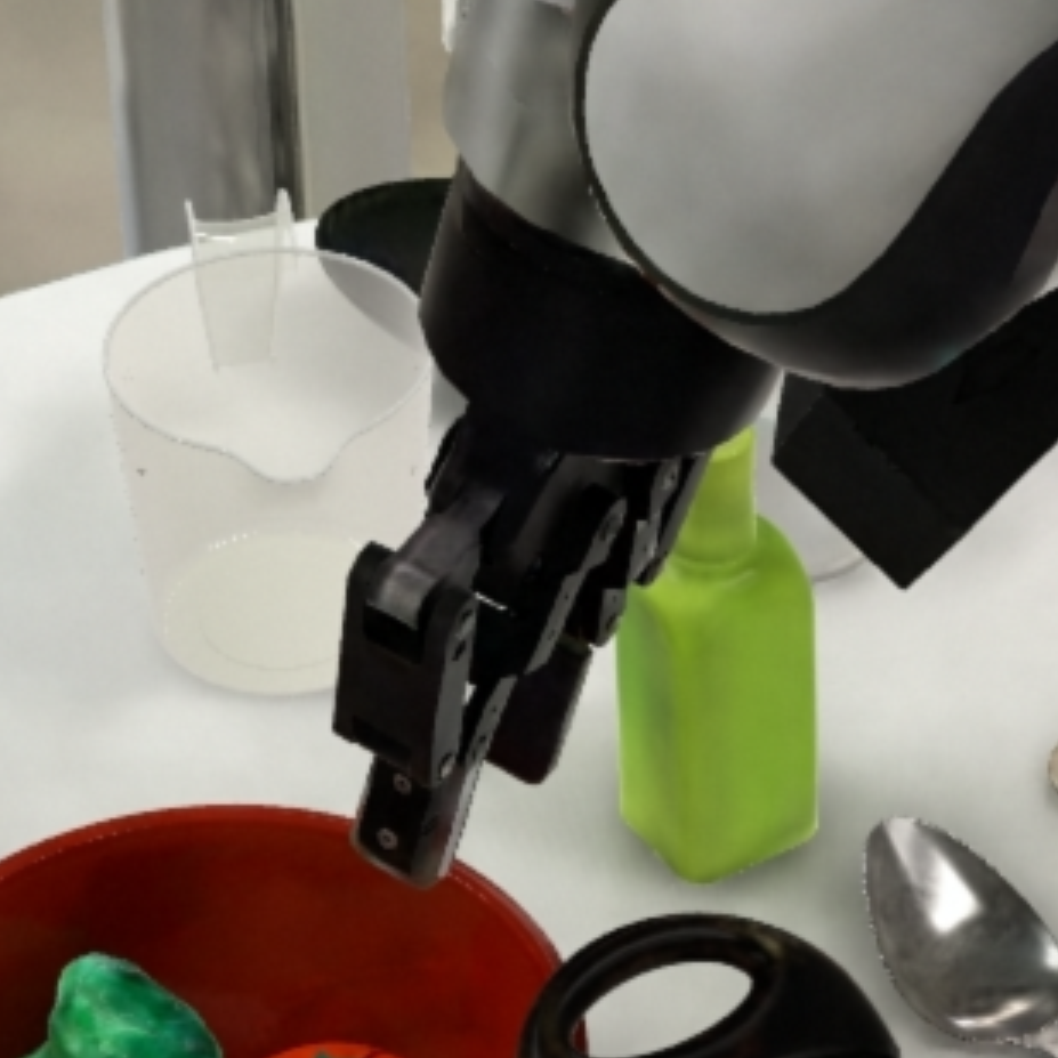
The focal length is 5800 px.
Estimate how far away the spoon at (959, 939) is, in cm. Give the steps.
Real span ≈ 6.8 cm
Edge pixels: (881, 822), (1036, 1054)
Apparent span = √((1036 − 881)² + (1054 − 822)²) = 279 px
Distance = focal length × real span / apparent span = 5800 × 6.8 / 279 = 141.4 cm
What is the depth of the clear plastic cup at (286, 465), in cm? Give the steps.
Real span ≈ 12.2 cm
Edge pixels: (240, 219), (328, 687)
Apparent span = √((328 − 240)² + (687 − 219)²) = 476 px
Distance = focal length × real span / apparent span = 5800 × 12.2 / 476 = 148.7 cm
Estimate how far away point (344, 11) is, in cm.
192.1
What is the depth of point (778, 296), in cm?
98.1
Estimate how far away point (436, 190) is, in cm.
155.0
